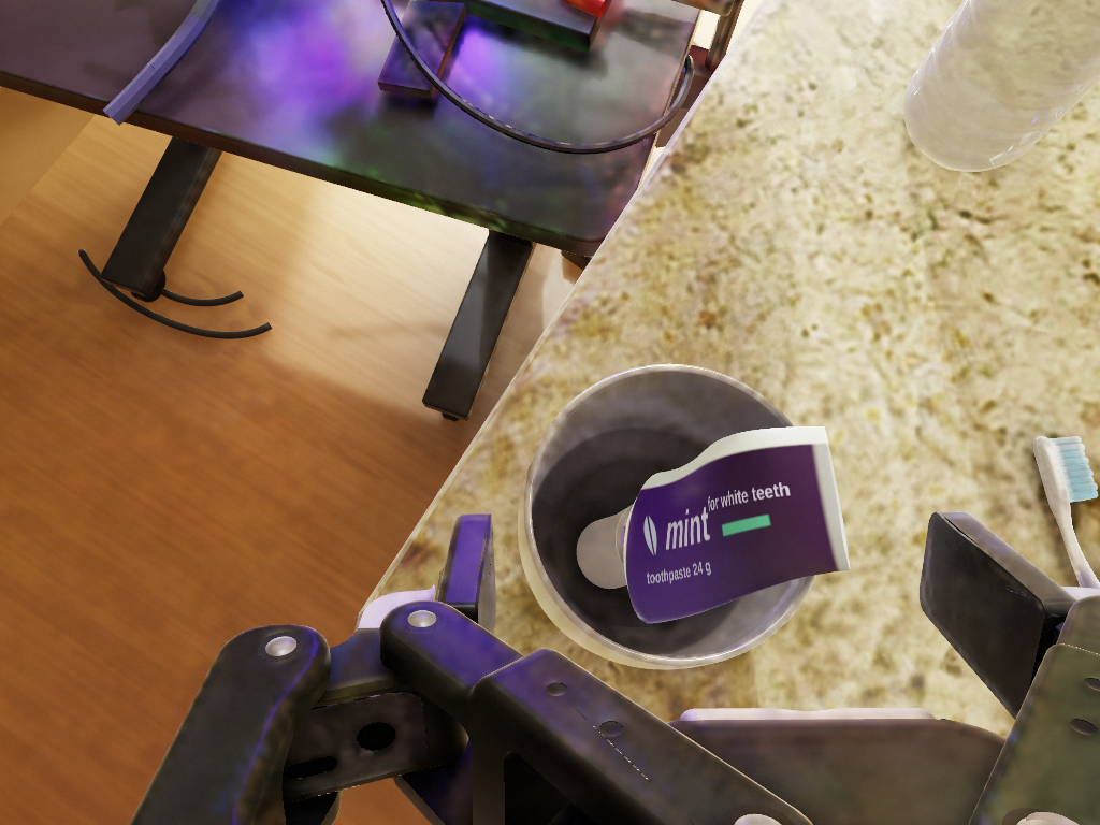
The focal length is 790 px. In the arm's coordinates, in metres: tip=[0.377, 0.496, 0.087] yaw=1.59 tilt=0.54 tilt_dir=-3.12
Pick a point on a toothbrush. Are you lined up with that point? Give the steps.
Toothbrush: at (1060, 466)
Where the gripper would land: (650, 553)
Gap right in the image ≈ 0.167 m
Gap up in the image ≈ 0.036 m
Image right, in the arm's axes = (cos(yaw), sin(yaw)) = (cos(1.59), sin(1.59)) = (-0.019, 1.000)
Image up, in the arm's axes = (-sin(yaw), cos(yaw)) = (-1.000, -0.019)
Move = gap right · image right + gap up · image up = 0.167 · (-0.019, 1.000) + 0.036 · (-1.000, -0.019) = (-0.039, 0.166) m
New position = tip + move = (0.377, 0.496) + (-0.039, 0.166) = (0.338, 0.662) m
Distance to move = √((-0.039)² + 0.166²) = 0.171 m
Lined up (within 0.02 m)? 0.171 ≥ 0.02, so no
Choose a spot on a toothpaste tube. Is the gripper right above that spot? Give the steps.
Toothpaste tube: at (721, 551)
Where the gripper would land: (650, 553)
Gap right in the image ≈ 0.015 m
Gap up in the image ≈ -0.002 m
Image right, in the arm's axes = (cos(yaw), sin(yaw)) = (cos(1.59), sin(1.59)) = (-0.019, 1.000)
Image up, in the arm's axes = (-sin(yaw), cos(yaw)) = (-1.000, -0.019)
Move = gap right · image right + gap up · image up = 0.015 · (-0.019, 1.000) + (-0.002) · (-1.000, -0.019) = (0.002, 0.015) m
New position = tip + move = (0.377, 0.496) + (0.002, 0.015) = (0.379, 0.511) m
Distance to move = √(0.002² + 0.015²) = 0.015 m
Lined up (within 0.02 m)? 0.015 < 0.02, so yes
